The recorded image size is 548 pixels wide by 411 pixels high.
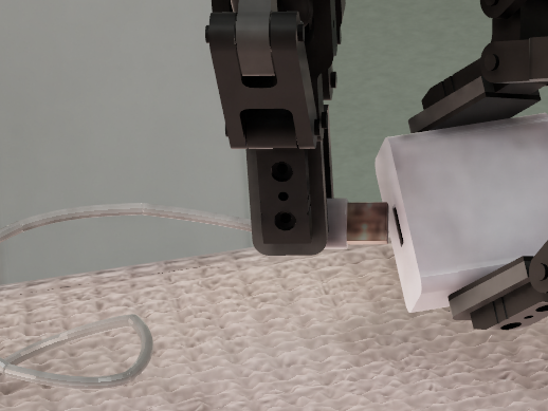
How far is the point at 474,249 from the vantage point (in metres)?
1.221

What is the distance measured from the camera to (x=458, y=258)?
4.002 ft

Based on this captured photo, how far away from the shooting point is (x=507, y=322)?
1216 mm

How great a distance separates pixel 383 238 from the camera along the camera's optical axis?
1.230m

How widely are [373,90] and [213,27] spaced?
2009mm

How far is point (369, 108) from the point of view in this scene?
10.246 ft

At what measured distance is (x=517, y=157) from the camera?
123.2 centimetres

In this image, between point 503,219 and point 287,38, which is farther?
point 503,219

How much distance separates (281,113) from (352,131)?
1.908 m

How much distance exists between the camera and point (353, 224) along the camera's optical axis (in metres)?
1.232

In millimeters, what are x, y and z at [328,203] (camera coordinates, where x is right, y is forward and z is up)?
(16, 1233, 1)

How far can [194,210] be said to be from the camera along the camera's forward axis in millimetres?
1241

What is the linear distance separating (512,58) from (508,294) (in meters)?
0.069

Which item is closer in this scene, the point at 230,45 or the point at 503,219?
the point at 230,45

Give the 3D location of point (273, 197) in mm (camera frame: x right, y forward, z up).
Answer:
(0, 1211, 2)

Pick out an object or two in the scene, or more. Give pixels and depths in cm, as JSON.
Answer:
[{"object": "cable", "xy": [135, 369], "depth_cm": 119.4}]
